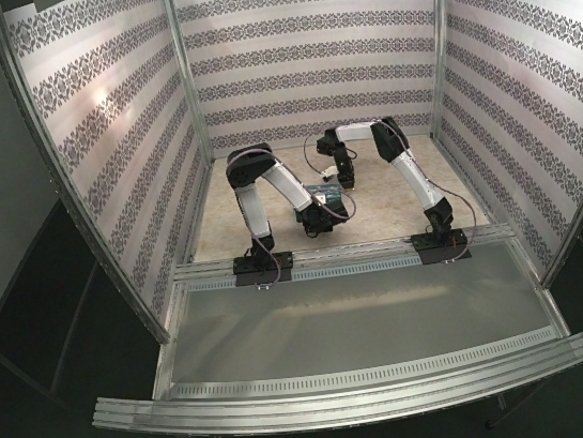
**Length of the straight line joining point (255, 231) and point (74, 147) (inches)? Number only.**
21.8

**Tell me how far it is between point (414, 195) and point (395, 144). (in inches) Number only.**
14.2

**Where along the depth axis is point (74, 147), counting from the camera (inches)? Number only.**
25.3

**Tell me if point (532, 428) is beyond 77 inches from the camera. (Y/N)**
N

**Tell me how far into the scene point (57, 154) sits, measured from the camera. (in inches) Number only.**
21.6

